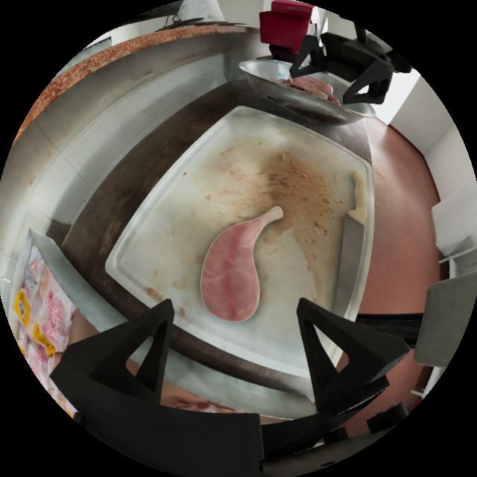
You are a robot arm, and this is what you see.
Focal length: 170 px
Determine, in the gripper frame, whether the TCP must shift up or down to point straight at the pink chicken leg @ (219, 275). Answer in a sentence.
Move down.

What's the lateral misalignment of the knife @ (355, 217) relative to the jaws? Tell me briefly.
Probably 21.4 cm to the right.

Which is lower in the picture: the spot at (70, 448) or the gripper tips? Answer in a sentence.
The spot at (70, 448) is lower in the picture.

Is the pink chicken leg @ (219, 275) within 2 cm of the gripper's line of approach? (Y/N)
N

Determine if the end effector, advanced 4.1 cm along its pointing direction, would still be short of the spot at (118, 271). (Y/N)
Y

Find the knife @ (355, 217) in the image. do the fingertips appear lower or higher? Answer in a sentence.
In the image, the fingertips appear lower than the knife @ (355, 217).

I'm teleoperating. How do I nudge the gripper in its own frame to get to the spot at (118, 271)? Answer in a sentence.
It's 18.2 cm to the left, 4.3 cm down and 10.3 cm forward in the gripper's frame.

